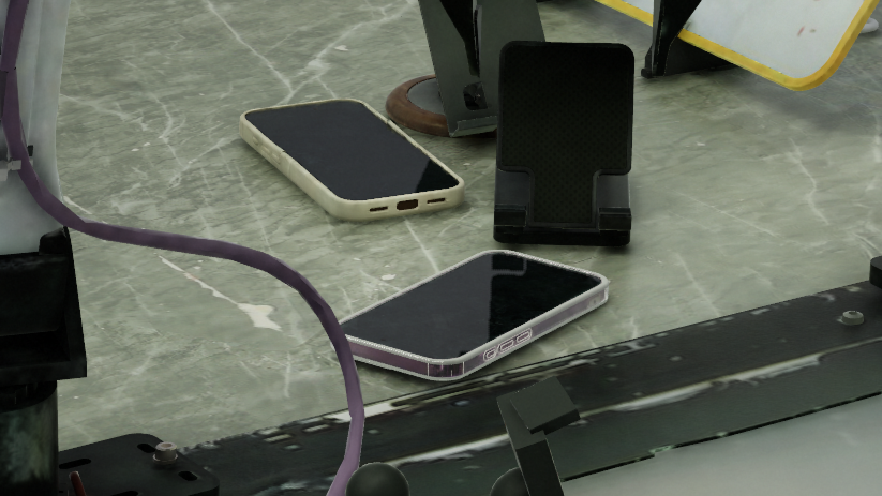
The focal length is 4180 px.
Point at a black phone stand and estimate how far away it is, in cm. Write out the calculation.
Location: (537, 153)
Edges: (562, 245), (567, 43)
Size in pixels = sqrt((567 - 562)**2 + (245 - 43)**2) = 202 px
True size ~ 10.4 cm
Depth = focal length * true size / size in pixels = 4180 * 10.4 / 202 = 215.2 cm
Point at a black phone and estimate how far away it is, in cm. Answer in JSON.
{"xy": [518, 311], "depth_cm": 204.5}
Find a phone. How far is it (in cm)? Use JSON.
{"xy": [365, 178], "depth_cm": 221.0}
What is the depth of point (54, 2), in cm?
163.4
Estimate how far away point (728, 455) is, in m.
1.917
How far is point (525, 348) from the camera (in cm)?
203.1
